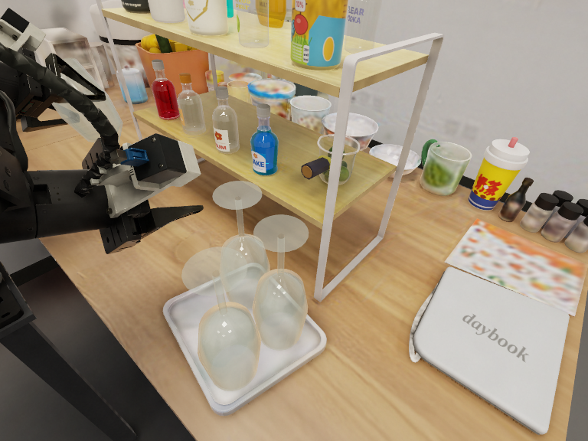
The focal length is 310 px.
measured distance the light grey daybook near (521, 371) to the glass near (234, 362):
393 millimetres.
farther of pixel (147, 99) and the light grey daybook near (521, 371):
Pixel (147, 99).
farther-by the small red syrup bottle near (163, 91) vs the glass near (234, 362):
238 millimetres.
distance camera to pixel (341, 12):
306 millimetres.
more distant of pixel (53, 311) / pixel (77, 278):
Pixel (53, 311).
